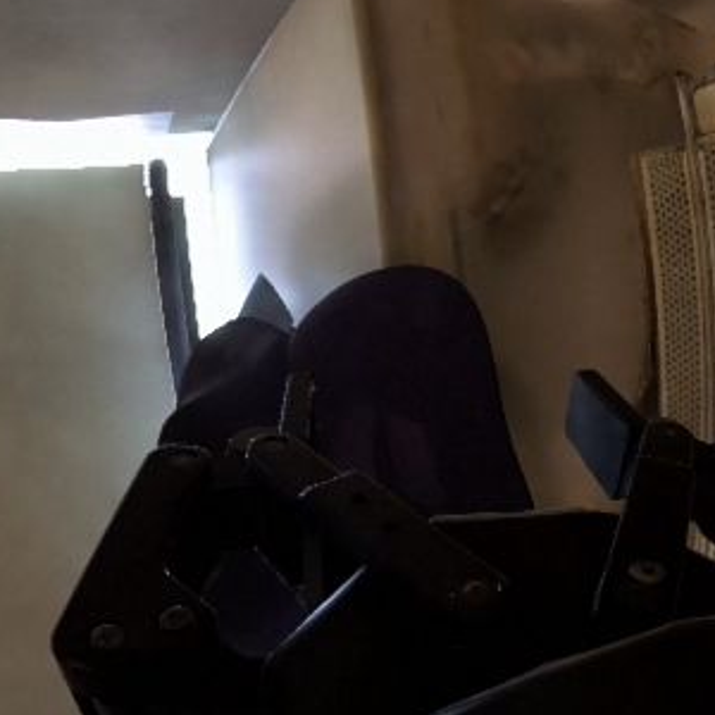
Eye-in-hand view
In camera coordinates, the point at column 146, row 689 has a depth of 6.9 centimetres.
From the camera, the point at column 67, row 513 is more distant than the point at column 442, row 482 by 33.3 centimetres.
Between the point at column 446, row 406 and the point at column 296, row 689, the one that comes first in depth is the point at column 296, row 689.
